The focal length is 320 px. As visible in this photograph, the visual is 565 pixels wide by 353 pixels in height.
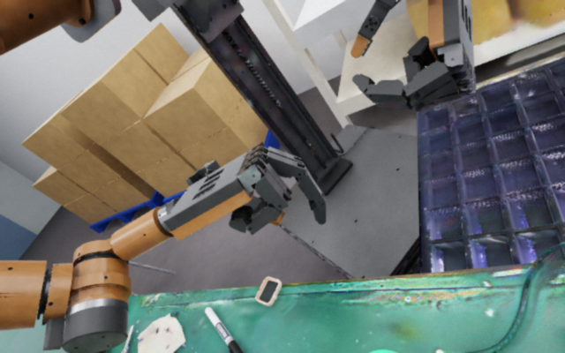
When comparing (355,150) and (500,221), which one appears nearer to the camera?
(500,221)

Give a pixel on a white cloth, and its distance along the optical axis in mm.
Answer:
[167,339], 596 mm

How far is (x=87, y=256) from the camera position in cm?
48.0

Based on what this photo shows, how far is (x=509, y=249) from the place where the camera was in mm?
523

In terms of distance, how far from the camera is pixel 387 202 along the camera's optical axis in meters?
1.023

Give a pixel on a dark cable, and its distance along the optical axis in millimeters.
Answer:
(523, 298), 337 millimeters

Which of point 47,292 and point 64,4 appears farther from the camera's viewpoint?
point 64,4

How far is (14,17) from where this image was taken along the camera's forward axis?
0.471 metres

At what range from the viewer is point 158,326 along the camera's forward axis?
62.4 centimetres

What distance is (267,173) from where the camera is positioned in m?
0.410

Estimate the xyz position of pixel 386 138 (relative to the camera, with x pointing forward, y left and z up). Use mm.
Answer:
(1229, -394, 146)

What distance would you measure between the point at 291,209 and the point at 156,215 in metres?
0.829

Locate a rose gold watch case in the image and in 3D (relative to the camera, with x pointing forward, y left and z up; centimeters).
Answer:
(269,293), at (53.8, 2.1, -19.5)

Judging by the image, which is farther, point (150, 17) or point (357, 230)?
point (357, 230)

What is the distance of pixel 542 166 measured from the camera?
0.555 meters

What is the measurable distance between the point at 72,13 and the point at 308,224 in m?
0.883

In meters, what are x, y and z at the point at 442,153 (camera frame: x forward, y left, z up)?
(0.720, -0.357, 0.052)

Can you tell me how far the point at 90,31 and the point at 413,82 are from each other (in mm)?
591

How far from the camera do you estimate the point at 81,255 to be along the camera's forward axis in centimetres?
47.6

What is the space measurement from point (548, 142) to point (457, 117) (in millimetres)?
210
